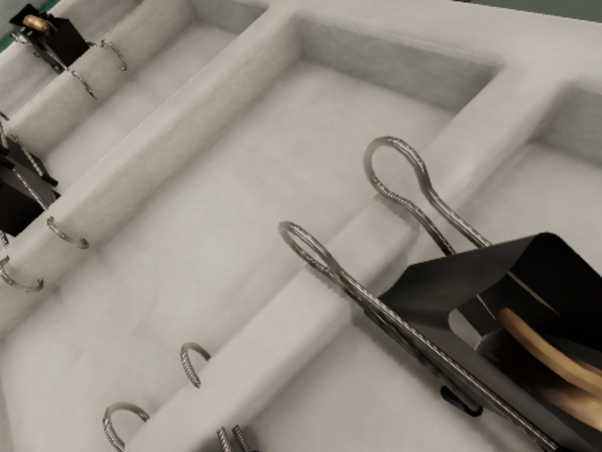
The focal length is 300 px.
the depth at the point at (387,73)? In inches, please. 5.4 inches, roughly.
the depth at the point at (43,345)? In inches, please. 4.2 inches, roughly.
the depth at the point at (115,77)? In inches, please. 7.1 inches, roughly.
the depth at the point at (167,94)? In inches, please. 6.9 inches, roughly.
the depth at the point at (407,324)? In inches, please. 2.5 inches, roughly.
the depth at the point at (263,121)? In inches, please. 5.9 inches, roughly.
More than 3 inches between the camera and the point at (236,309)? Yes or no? yes
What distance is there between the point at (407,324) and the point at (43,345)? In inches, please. About 5.7 inches apart.
